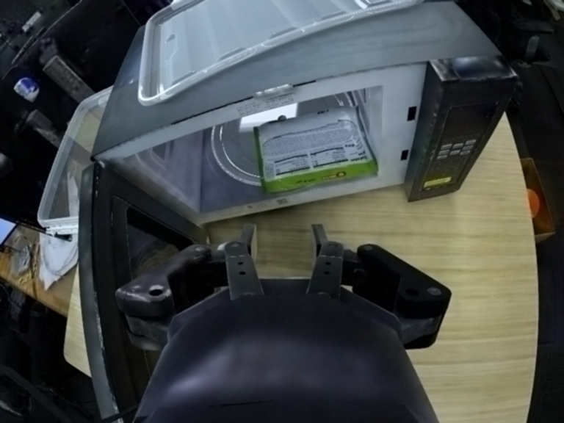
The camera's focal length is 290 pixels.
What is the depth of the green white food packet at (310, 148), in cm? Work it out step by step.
Real size ~ 15.5 cm
Edges: (257, 160), (365, 137)
Apparent size = sqrt((365 - 257)**2 + (160 - 137)**2) = 110 px
Distance from the camera = focal length * real size / apparent size = 290 * 15.5 / 110 = 40.9 cm
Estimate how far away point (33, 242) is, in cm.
89.3
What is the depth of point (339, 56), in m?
0.214
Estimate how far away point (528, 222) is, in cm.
33.8
